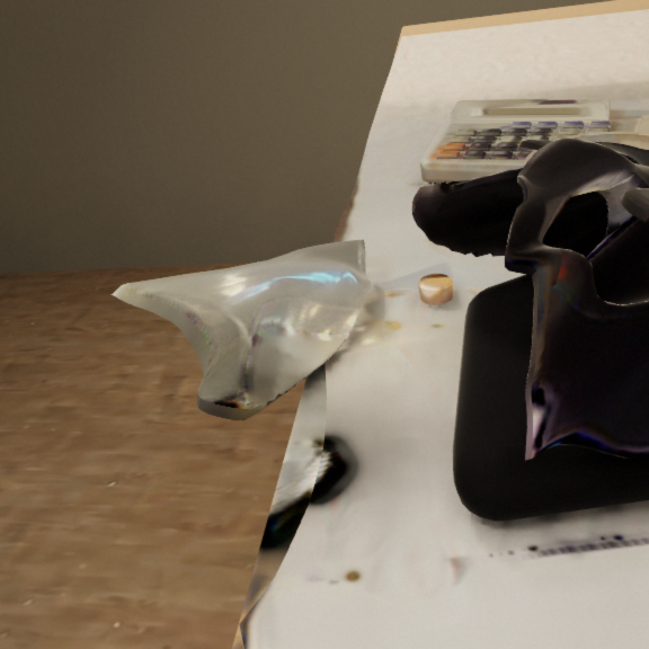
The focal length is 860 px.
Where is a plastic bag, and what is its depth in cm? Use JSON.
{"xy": [257, 334], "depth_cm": 38.1}
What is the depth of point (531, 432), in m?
0.247
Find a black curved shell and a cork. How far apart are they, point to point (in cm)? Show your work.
Black curved shell: pixel (556, 384), depth ≈ 24.5 cm
Cork: pixel (429, 292), depth ≈ 42.0 cm
Difference in the image plane ≈ 3.3 cm
Depth difference = 42.0 - 24.5 = 17.5 cm
Total distance = √(difference in the image plane² + depth difference²) = √(3.3² + 17.5²) = 17.8 cm
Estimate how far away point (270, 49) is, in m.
2.242
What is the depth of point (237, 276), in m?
0.415
